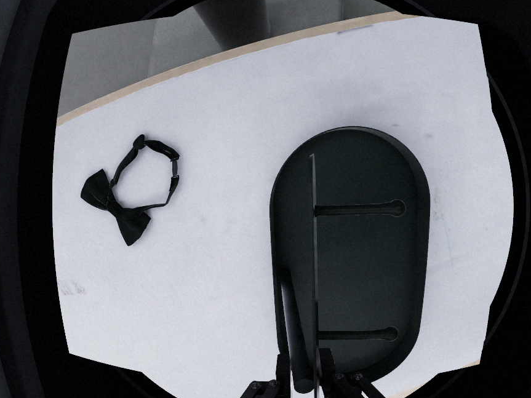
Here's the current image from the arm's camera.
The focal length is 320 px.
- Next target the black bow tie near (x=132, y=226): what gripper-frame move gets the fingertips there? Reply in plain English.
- For the tool tip to get to the black bow tie, move it 19 centimeters left, 4 centimeters up and 18 centimeters forward.
